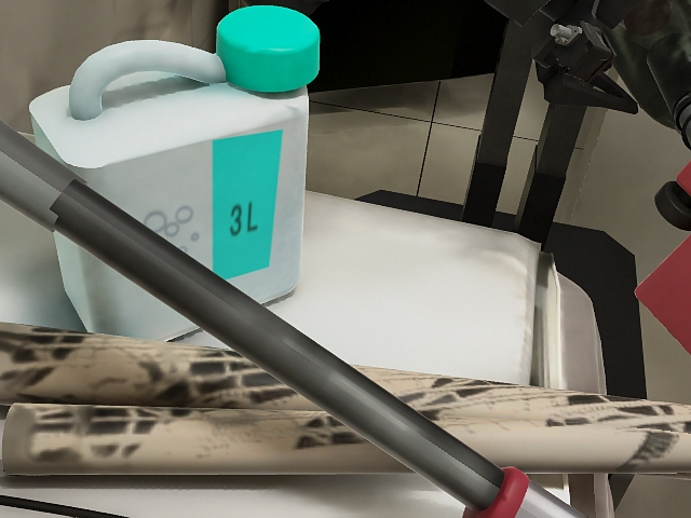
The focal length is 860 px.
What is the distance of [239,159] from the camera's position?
511 millimetres

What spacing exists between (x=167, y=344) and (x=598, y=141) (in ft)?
5.068

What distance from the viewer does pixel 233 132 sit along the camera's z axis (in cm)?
49.7

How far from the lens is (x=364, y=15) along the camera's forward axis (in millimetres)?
2059

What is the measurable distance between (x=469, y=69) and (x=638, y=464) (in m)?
1.894

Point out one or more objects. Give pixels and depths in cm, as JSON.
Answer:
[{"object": "black cord", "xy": [55, 510], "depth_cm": 45.0}]

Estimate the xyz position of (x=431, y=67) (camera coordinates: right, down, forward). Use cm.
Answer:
(22.2, -49.5, 222.2)

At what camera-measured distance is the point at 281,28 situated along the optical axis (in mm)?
517

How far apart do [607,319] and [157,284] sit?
135.4cm

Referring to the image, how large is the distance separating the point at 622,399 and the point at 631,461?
0.123 feet

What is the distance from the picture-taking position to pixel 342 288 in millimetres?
640

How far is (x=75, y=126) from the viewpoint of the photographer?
1.564ft

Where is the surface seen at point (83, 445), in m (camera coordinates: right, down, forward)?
(-0.136, 0.097, 0.449)

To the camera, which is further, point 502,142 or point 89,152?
point 502,142

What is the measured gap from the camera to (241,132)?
0.500 metres

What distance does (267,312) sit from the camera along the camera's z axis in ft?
1.375

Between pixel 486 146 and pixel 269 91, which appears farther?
pixel 486 146

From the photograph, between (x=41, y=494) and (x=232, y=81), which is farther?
(x=232, y=81)
